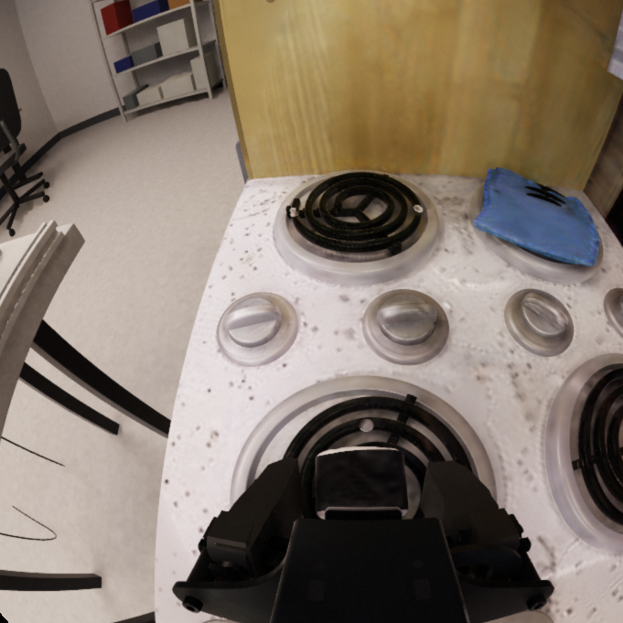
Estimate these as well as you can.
Query: Tell me the distance from the viewpoint to the blue cloth at (536, 227). No need to be exact. Reply in plain English.
Result: I'd say 21 centimeters.
Query: Can you tell how far the stove knob at (263, 325) is from the camera? No need to be exact. Reply in plain English.
Result: Roughly 20 centimeters from the viewpoint.
Query: Can you estimate how far the blue cloth at (536, 227) is from the stove knob at (263, 325)? No need to be exact. Reply in plain English.
Result: 22 centimeters or so.
Query: I want to know how far pixel (128, 342) is from pixel (246, 199). No need to be exact. Reply in plain English.
Result: Just about 90 centimeters.
Query: Camera-wise, pixel (128, 342) or pixel (91, 480), which is closer? Reply in plain English.
Result: Pixel (91, 480), it seems.
